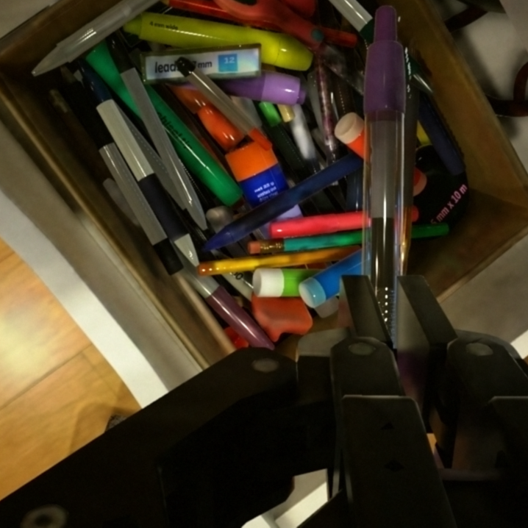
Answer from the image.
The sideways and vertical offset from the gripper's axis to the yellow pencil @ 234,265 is 1.9 in left and 2.5 in down.
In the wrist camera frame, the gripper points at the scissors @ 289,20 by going up.
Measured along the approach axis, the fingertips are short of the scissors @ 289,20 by 9.1 in.
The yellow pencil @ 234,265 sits 8.3 in from the gripper's fingertips.
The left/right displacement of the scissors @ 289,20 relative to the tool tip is 0.7 in left.
